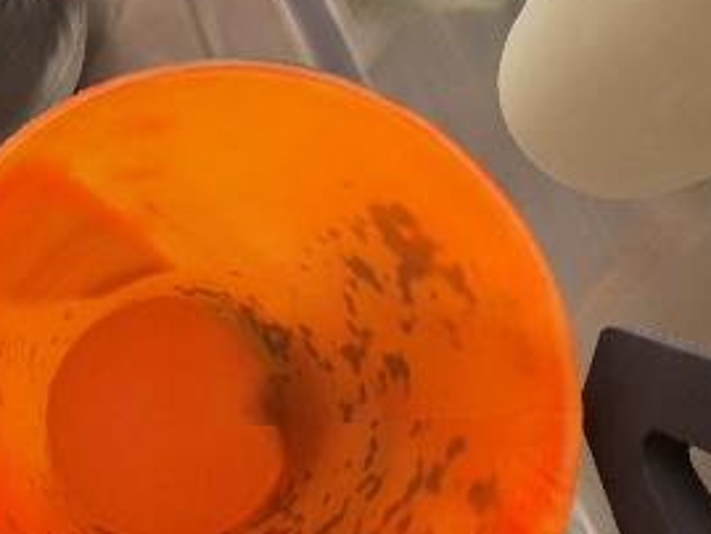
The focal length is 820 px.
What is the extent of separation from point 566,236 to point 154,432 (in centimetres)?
11.5

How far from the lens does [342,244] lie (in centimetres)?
14.2

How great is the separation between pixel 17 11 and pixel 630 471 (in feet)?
0.435

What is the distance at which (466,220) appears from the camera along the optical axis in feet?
0.378

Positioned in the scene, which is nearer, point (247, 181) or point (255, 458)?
point (247, 181)

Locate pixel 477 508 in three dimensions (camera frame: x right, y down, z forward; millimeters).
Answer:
(16, 33, 117)

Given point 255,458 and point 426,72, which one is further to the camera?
point 426,72

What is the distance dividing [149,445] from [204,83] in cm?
11.8

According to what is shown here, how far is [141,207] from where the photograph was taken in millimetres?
139

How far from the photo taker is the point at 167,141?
0.118 metres

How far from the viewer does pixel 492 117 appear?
22.9cm

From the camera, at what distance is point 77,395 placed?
0.192 metres

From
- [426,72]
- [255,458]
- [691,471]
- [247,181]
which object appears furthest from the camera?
[426,72]

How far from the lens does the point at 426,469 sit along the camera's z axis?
5.27 inches

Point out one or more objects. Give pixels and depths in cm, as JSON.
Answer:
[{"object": "orange cup", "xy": [173, 485], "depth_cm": 19.5}]

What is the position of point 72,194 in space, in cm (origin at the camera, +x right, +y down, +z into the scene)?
(-4.2, -1.1, 11.7)

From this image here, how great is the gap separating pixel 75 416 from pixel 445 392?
0.102 m

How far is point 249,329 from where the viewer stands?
20.2cm
